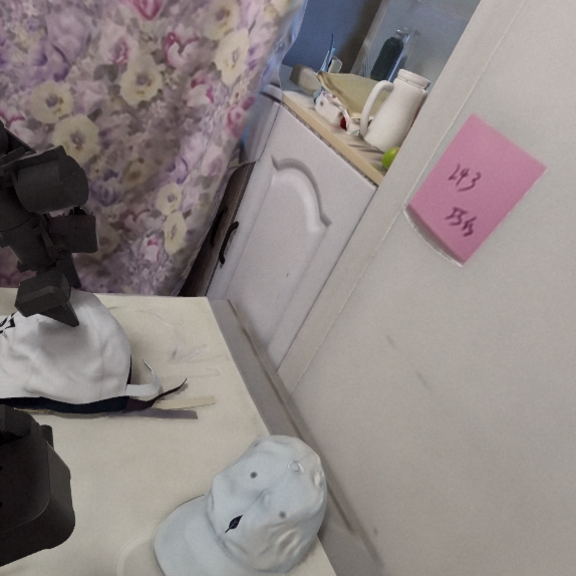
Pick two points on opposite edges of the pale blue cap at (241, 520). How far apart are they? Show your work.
Real span ≈ 15.7 cm
Edges: (210, 484), (286, 572)
Span in the image = sqrt((286 - 210)^2 + (572 - 484)^2) = 116 px
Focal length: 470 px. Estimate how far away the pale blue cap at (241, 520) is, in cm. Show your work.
Distance from the camera = focal length * real span / span in the image = 470 * 15.7 / 116 = 63.6 cm
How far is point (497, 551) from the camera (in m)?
0.56
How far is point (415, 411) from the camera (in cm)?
67.8
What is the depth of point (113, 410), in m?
0.75
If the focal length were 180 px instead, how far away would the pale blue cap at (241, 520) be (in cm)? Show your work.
Distance from the camera = focal length * real span / span in the image = 180 * 15.7 / 116 = 24.4 cm
